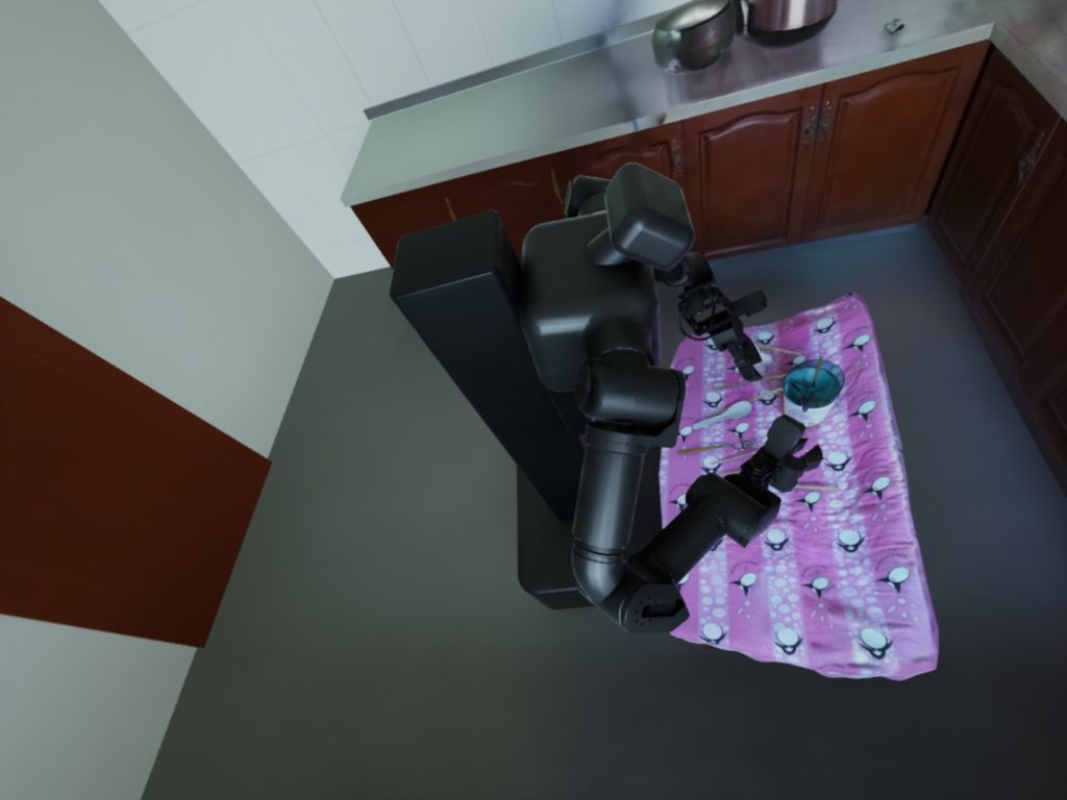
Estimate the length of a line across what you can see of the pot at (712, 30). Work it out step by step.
Real size: about 27.2 cm
Opposite edges: (651, 37), (733, 37)
Apparent size = 733 - 651 = 82 px
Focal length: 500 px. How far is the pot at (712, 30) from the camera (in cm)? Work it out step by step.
Depth = focal length * real size / apparent size = 500 * 27.2 / 82 = 165.9 cm
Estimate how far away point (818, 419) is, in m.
1.249
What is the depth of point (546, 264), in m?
0.818
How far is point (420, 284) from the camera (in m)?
0.770
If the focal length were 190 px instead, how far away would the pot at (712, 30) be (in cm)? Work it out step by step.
Depth = focal length * real size / apparent size = 190 * 27.2 / 82 = 63.0 cm
